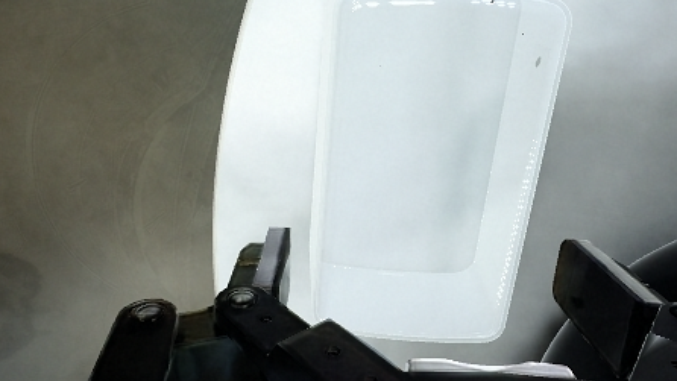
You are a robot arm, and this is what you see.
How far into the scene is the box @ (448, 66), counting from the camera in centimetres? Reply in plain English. About 16.2 cm from the camera.
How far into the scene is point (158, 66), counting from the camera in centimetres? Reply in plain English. About 92.7 cm from the camera.
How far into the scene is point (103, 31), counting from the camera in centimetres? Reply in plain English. About 90.2 cm from the camera.
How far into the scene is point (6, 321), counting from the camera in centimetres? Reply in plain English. About 115.0 cm from the camera.
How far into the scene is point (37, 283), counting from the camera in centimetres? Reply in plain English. About 111.1 cm from the camera.
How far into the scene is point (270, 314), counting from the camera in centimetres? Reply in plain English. About 10.7 cm from the camera.
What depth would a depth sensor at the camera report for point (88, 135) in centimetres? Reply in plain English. Looks like 98.0 cm.
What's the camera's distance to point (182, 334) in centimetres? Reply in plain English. Roughly 10.6 cm from the viewpoint.
